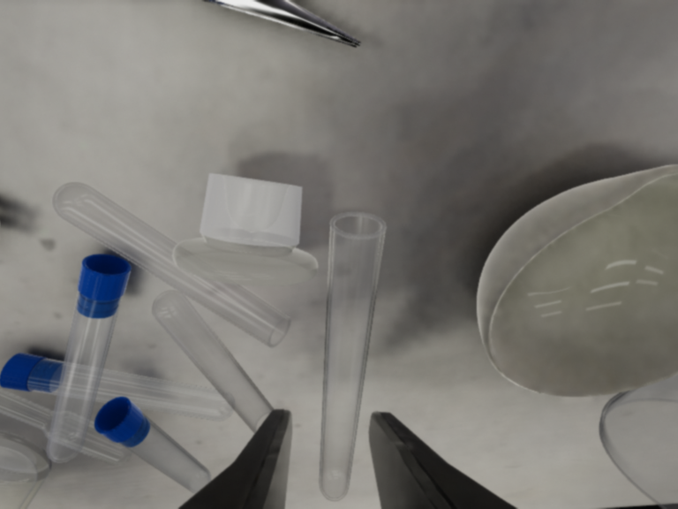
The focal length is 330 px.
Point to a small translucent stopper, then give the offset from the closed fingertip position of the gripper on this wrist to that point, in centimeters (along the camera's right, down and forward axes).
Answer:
(254,251), offset (-1.6, -4.9, -3.3)

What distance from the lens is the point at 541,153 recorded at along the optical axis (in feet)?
0.302

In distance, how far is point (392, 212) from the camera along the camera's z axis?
0.324 ft

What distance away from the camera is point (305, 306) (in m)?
0.116

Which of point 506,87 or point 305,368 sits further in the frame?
point 305,368

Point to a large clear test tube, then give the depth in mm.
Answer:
[357,261], 88 mm

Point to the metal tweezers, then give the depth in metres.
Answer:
[282, 14], 0.063 metres

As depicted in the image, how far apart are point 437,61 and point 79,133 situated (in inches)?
3.61

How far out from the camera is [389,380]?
0.139m

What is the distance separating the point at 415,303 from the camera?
4.62 inches

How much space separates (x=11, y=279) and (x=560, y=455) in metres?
0.247

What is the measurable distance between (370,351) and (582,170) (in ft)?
0.286

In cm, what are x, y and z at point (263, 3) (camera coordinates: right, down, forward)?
(-1.5, -4.8, 6.2)

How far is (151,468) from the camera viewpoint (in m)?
0.171

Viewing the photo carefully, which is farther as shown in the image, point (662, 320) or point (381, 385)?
point (381, 385)

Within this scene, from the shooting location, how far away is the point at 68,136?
82 millimetres

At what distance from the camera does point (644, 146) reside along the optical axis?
0.093 metres

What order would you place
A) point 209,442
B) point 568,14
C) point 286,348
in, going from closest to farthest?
point 568,14 < point 286,348 < point 209,442

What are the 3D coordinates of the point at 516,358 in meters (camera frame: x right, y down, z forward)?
(0.052, 0.031, 0.104)

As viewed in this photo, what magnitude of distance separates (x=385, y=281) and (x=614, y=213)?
6.5cm
